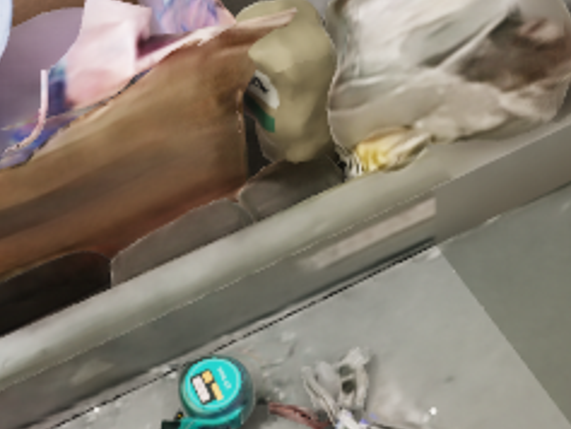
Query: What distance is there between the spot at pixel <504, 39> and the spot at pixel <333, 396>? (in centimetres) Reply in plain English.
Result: approx 32.9 cm
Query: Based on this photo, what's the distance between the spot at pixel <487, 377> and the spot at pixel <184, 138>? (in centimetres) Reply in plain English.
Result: Around 32.2 cm.
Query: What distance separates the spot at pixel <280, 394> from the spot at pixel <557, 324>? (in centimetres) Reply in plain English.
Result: About 24.4 cm apart.
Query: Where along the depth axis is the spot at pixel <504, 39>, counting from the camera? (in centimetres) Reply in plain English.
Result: The spot at pixel <504, 39> sits about 101.1 cm away.
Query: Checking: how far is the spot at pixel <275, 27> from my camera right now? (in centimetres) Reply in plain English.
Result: Somewhere near 102.2 cm.
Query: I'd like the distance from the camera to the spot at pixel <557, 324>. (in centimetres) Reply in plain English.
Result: 105.0 cm or so.
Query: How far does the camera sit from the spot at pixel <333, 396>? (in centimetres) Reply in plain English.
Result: 101.7 cm, roughly.
